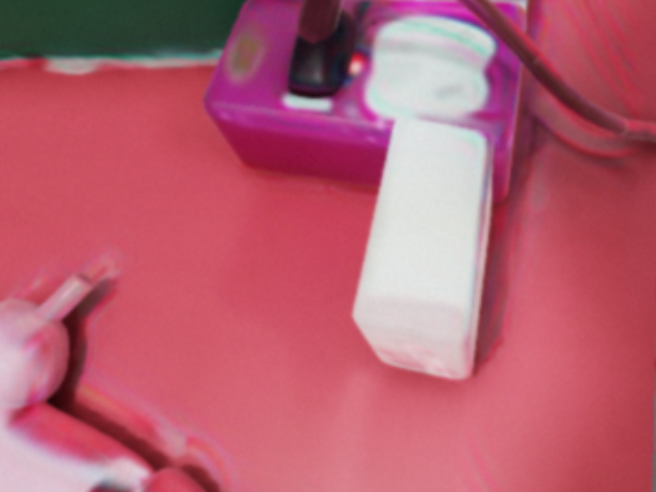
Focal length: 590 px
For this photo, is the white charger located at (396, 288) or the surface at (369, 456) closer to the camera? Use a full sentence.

The white charger located at (396, 288) and the surface at (369, 456) differ in depth, and the closer of them is the white charger located at (396, 288).

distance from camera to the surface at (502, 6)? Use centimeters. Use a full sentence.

In this image, the depth of the surface at (502, 6) is roughly 18.5 cm.

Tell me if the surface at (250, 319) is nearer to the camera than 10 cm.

No.

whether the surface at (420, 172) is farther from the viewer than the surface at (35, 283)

No.

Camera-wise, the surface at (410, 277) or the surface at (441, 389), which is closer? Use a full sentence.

Of the surface at (410, 277) and the surface at (441, 389), the camera is closer to the surface at (410, 277).

